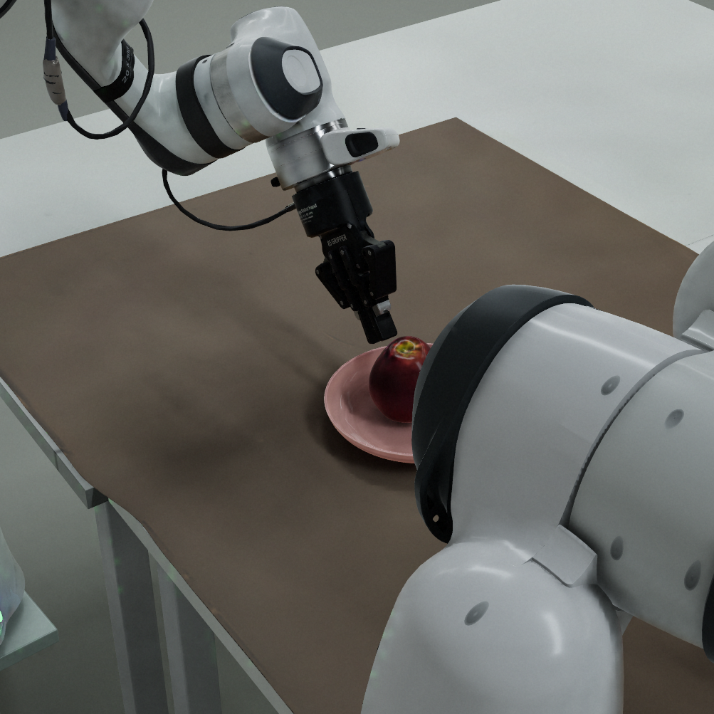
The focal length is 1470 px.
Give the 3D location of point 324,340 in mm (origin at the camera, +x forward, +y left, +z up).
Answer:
(1665, 36, 19)

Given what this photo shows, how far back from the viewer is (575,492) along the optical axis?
0.58 metres

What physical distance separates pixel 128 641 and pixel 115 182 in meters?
0.67

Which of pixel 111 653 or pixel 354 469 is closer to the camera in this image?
pixel 354 469

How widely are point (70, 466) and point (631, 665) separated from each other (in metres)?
0.59

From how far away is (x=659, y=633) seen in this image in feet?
4.21

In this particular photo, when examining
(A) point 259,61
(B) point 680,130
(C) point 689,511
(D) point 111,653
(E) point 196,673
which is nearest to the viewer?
(C) point 689,511

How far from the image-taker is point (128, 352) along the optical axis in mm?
1654

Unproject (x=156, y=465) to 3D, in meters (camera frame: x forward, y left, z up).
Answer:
(1.484, 0.202, -0.109)

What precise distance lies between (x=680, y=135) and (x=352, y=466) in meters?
0.87

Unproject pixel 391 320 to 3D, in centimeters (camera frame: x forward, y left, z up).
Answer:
(154.6, -3.7, 3.8)

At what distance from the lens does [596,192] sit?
194.7 cm

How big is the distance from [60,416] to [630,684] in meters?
0.67

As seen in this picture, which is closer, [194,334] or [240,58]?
[240,58]

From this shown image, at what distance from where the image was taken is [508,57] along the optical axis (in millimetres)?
2331

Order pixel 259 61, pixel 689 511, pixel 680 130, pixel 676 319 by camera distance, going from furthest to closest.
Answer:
pixel 680 130 > pixel 259 61 > pixel 676 319 > pixel 689 511

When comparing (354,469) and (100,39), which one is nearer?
(100,39)

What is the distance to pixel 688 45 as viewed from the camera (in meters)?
2.35

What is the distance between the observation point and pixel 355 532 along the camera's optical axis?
54.94 inches

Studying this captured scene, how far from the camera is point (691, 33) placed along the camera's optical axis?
2393mm

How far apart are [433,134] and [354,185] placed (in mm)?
609

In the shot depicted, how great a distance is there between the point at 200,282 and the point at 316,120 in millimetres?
351

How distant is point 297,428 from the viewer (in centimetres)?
152.9
